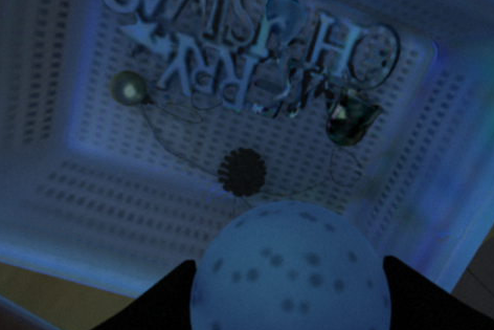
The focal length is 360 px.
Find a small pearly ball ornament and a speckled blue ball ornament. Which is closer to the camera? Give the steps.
Small pearly ball ornament: pixel (124, 89), depth ≈ 26.8 cm
Speckled blue ball ornament: pixel (317, 326), depth ≈ 8.1 cm
Compare the depths: 8.1 < 26.8
Closer to the camera: speckled blue ball ornament
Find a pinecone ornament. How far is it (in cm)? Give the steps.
Position in the image: (239, 172)
Edge pixels: (231, 191), (255, 152)
Size in the image = sqrt((255 - 231)^2 + (191 - 152)^2) = 46 px
Real size ≈ 3.7 cm
Distance = focal length * real size / size in the image = 360 * 3.7 / 46 = 29.0 cm
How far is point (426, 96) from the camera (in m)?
0.292
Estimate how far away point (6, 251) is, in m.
0.228
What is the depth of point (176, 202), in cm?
31.0
